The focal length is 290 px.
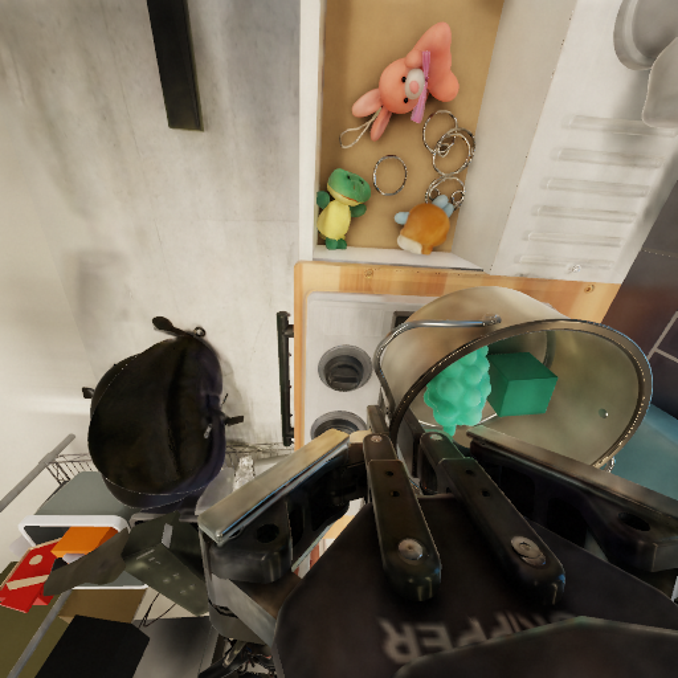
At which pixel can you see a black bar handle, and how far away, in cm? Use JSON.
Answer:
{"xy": [284, 362], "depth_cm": 34.3}

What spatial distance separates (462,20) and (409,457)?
0.348m

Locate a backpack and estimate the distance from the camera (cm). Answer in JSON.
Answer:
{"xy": [174, 445], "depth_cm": 72.6}

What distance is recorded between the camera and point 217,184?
705 mm

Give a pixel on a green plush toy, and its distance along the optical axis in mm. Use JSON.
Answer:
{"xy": [331, 221], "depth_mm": 270}

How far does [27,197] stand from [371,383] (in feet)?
3.221

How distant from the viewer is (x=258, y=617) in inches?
2.55

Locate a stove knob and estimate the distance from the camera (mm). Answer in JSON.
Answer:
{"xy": [350, 379], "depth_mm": 249}

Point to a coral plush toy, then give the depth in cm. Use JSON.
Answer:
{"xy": [405, 96], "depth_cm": 23.4}

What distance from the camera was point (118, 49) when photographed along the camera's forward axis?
0.588 meters

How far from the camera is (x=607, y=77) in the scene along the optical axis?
0.603 ft

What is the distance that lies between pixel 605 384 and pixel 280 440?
3.550 ft

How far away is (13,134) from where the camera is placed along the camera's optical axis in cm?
64.7

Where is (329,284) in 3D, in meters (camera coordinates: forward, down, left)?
(0.242, -0.046, 0.008)

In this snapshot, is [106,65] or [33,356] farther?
[33,356]

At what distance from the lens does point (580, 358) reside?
0.170 m

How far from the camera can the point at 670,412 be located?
20.7cm

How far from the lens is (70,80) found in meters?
0.607

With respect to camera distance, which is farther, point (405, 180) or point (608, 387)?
point (405, 180)

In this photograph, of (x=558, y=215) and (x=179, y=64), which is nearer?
(x=558, y=215)

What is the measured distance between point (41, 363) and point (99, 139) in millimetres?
717

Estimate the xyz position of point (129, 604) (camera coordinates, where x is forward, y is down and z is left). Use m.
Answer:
(1.001, 0.920, 0.727)
